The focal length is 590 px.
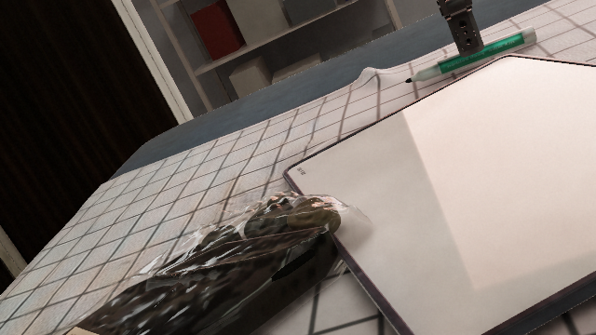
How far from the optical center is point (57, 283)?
0.524m

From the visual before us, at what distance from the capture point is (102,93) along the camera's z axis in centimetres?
131.8

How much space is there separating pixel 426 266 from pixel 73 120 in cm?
112.5

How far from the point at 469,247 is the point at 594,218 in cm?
5.6

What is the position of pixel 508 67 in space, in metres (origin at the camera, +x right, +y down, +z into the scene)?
(0.174, -0.082, 0.488)

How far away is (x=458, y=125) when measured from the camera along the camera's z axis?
0.424 metres

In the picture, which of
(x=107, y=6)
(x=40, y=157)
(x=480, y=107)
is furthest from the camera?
(x=107, y=6)

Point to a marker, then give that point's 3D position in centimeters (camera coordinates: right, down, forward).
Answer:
(508, 40), at (19.1, -11.5, 53.7)

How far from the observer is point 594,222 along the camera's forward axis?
0.846 ft

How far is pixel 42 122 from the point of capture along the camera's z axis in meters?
1.209

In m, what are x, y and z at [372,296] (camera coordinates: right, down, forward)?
(0.035, 0.061, 0.279)

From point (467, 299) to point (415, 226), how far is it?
77 mm

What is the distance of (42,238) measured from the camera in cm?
118.2

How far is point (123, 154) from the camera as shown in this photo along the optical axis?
1338 mm

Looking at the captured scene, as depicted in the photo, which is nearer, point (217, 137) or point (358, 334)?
point (358, 334)

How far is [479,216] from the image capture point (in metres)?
0.303

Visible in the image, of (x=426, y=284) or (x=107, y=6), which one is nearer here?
(x=426, y=284)

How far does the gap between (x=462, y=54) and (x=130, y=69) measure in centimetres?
101.3
